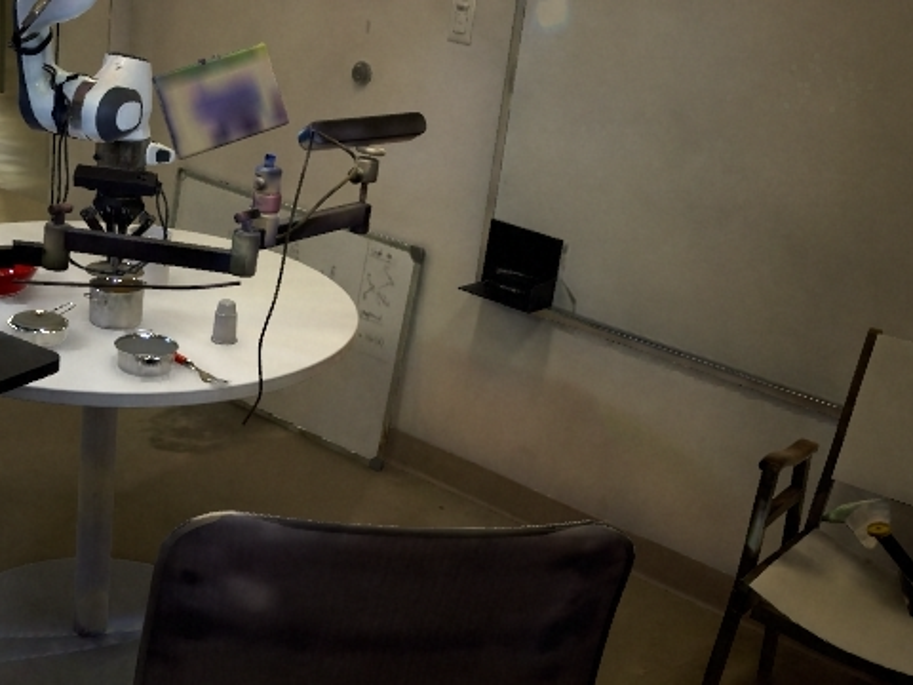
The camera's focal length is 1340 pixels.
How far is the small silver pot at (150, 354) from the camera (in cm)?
205.6
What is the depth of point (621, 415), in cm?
309.4
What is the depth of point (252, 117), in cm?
156.6
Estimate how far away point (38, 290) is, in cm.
238.3
